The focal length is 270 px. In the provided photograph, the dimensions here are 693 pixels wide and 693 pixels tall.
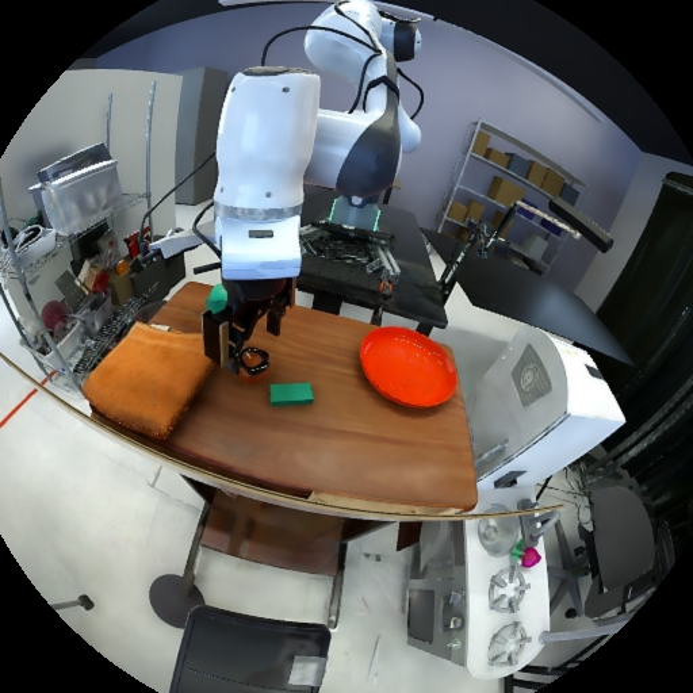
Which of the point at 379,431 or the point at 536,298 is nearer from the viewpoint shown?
the point at 379,431

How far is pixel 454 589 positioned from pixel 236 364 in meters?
0.75

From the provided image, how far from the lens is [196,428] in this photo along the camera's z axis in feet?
1.00

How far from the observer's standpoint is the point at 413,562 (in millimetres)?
710

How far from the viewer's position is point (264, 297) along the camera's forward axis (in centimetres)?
27.2

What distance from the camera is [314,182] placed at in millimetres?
264

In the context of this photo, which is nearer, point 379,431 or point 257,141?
point 257,141

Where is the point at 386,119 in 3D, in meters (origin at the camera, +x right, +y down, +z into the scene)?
(0.043, -0.243, 0.217)

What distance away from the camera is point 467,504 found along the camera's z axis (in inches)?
12.20

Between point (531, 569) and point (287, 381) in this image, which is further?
point (531, 569)

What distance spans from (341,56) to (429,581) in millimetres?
1190

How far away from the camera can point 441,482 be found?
330 millimetres

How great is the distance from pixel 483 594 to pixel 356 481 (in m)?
0.55

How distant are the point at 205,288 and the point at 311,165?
0.38 m

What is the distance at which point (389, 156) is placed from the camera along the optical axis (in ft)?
0.74

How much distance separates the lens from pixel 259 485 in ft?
1.06

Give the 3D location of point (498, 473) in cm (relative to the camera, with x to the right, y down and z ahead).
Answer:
(37.2, 30.9, 54.1)
